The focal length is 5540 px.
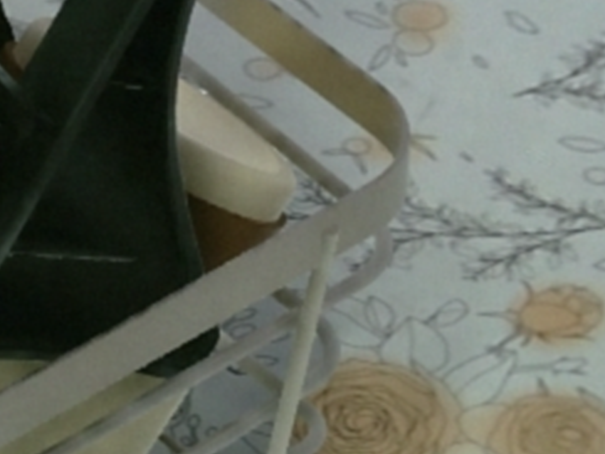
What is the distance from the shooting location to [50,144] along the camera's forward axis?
105.1cm

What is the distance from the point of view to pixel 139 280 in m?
1.104

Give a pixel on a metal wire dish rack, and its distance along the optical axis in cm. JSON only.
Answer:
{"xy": [82, 373], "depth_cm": 107.0}

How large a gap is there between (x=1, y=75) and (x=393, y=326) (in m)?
0.203

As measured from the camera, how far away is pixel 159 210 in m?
1.098

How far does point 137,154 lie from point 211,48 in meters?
0.226

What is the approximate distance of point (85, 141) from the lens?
1.078 metres

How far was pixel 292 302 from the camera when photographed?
1.166 meters

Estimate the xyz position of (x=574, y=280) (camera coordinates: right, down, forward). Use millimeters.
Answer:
(61, 12, 1253)

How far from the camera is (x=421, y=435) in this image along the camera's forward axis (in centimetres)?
121.5

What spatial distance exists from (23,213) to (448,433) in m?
0.189

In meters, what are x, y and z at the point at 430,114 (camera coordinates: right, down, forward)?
(0.030, -0.026, 1.294)

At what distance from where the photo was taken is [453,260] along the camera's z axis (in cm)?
125.7

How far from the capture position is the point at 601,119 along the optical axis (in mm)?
1294
